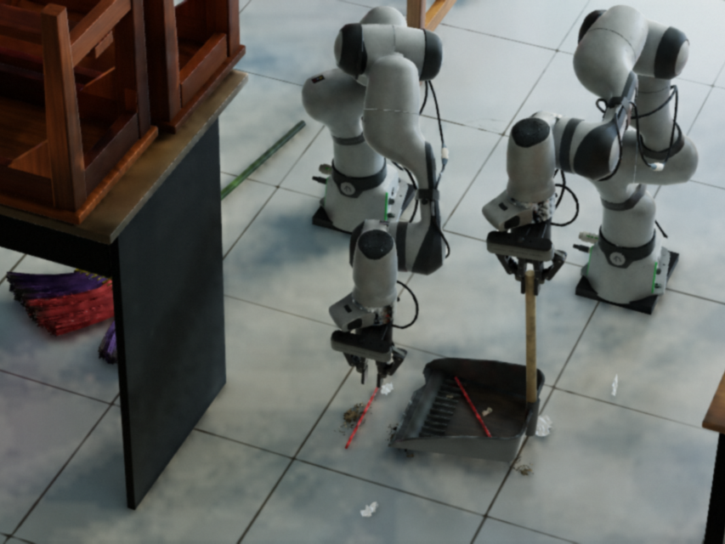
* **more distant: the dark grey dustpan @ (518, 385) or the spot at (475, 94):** the spot at (475, 94)
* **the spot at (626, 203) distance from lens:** 447 centimetres
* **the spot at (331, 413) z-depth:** 435 centimetres
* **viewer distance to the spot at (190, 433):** 430 centimetres
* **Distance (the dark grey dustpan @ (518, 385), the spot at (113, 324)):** 87 centimetres
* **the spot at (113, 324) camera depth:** 453 centimetres
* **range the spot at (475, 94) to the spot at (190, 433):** 136 centimetres
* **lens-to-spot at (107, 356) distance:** 446 centimetres
